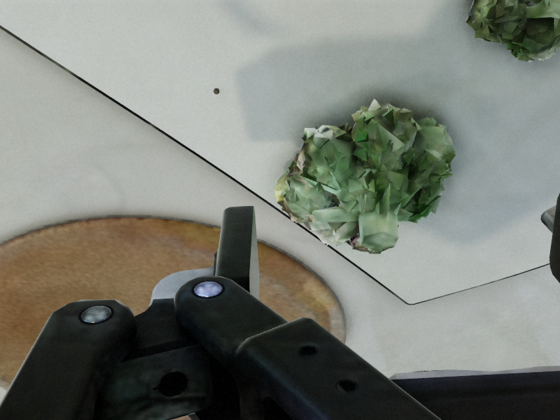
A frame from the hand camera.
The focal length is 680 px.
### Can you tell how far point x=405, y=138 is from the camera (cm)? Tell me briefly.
The camera sees point x=405, y=138 at a depth of 20.5 centimetres.

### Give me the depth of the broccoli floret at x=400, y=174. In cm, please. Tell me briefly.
The distance between the lens and the broccoli floret at x=400, y=174 is 21.1 centimetres.

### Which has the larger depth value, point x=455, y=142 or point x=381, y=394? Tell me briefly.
Of the pair point x=455, y=142 and point x=381, y=394, the one farther out is point x=455, y=142.

